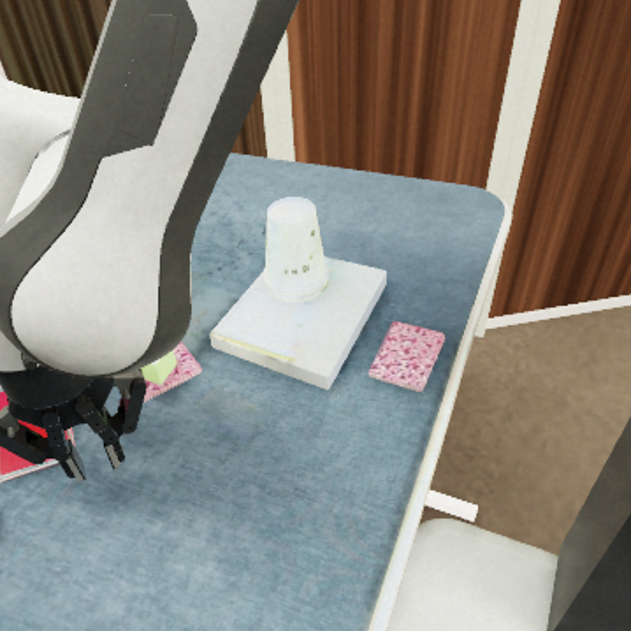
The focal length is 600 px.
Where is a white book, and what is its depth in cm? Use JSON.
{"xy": [264, 320], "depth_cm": 69.7}
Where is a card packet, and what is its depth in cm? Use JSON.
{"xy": [394, 359], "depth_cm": 65.4}
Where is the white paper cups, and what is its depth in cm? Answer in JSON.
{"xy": [285, 234], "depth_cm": 66.0}
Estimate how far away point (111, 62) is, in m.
0.22
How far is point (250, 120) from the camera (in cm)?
135.9
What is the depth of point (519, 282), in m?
1.54
